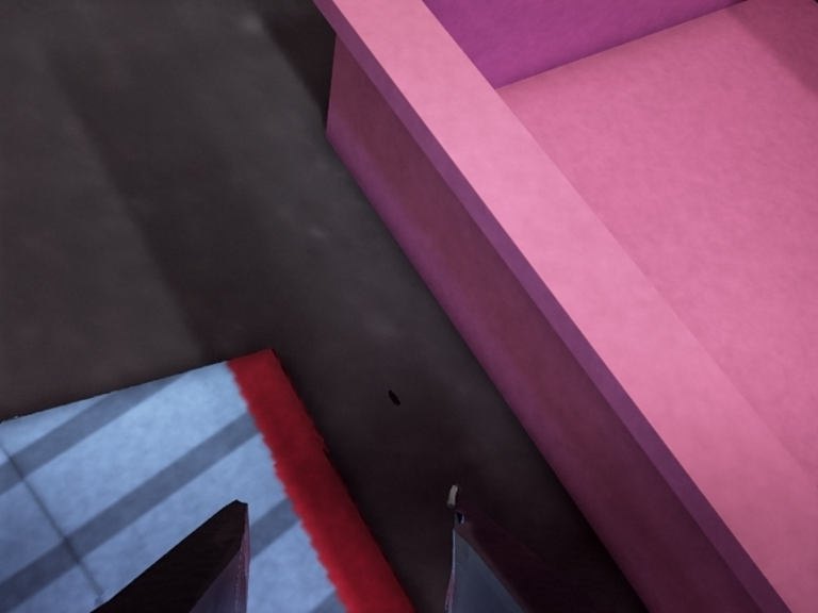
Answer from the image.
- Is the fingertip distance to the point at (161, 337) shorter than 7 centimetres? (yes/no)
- no
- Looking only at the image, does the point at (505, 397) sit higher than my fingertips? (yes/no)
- yes
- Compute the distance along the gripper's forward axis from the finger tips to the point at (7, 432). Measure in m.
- about 0.079 metres
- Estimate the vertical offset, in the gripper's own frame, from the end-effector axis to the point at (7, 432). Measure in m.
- 0.018 metres down
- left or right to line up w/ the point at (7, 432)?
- left
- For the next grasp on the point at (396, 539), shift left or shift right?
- right
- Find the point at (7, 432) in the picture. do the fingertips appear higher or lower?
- lower
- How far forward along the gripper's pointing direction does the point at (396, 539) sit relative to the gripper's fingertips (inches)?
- about 2.7 inches
